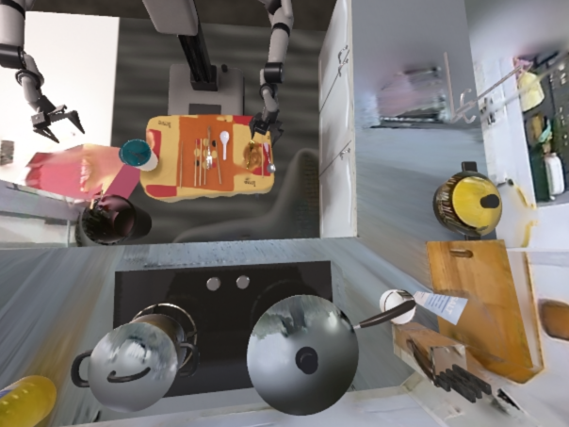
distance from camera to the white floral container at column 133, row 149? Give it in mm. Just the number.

1112

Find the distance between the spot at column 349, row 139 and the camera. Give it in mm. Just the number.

1147

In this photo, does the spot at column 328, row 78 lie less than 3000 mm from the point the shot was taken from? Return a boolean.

True

